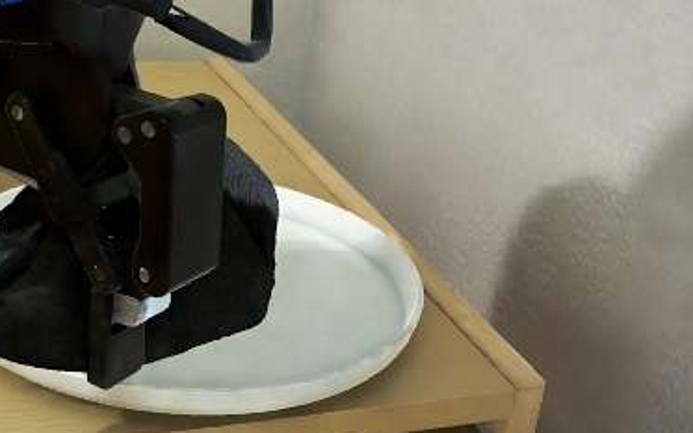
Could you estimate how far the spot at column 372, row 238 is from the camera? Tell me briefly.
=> 76.2cm, roughly.
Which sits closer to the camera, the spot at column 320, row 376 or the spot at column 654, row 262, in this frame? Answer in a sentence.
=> I'd say the spot at column 320, row 376.
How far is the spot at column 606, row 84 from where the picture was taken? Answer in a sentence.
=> The depth is 76.9cm.
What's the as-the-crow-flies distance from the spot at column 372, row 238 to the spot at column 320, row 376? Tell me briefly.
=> About 17.9cm, straight-line.
